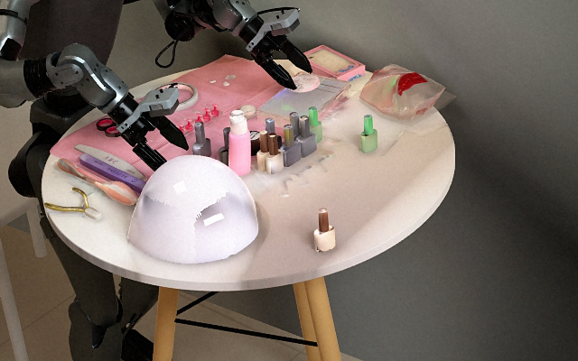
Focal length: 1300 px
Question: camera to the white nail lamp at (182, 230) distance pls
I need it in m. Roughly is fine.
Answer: Around 2.0 m

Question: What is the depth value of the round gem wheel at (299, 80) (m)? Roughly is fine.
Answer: Around 2.4 m

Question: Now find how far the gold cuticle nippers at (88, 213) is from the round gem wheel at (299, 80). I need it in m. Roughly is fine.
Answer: Around 0.5 m

